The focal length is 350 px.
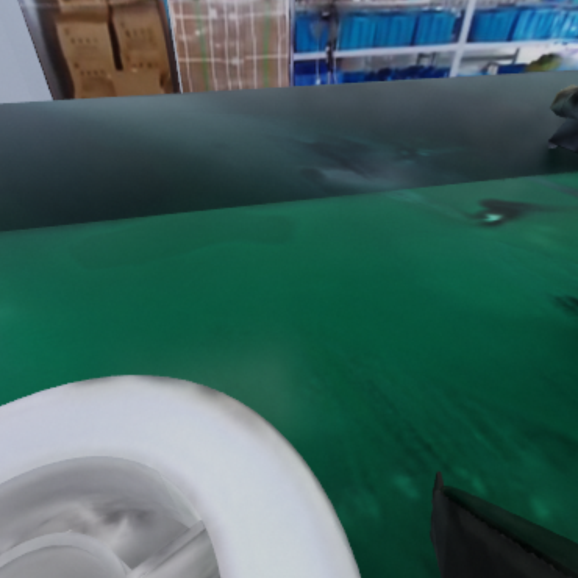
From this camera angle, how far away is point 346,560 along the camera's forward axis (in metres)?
0.038

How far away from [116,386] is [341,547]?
0.126ft

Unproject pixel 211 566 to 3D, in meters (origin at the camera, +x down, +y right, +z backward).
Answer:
(0.037, -0.011, -0.046)

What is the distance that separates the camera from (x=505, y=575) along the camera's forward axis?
0.050 m

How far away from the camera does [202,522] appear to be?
4.0 cm

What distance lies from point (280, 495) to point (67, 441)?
30 mm

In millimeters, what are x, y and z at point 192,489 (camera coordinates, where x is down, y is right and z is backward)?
(25, -12, -42)

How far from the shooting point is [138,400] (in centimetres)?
5.2

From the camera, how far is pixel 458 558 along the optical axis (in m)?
0.061

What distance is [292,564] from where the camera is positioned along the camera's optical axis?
0.037 meters

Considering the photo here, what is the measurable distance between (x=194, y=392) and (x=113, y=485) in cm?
1.7

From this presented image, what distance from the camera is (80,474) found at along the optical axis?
0.047 metres

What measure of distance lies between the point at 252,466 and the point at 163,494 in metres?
0.015

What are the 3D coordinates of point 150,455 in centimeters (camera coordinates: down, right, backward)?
(2.2, -1.9, -4.5)

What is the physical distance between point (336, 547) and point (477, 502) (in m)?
0.035

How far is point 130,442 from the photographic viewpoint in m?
0.046

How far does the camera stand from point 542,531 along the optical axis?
0.051 m
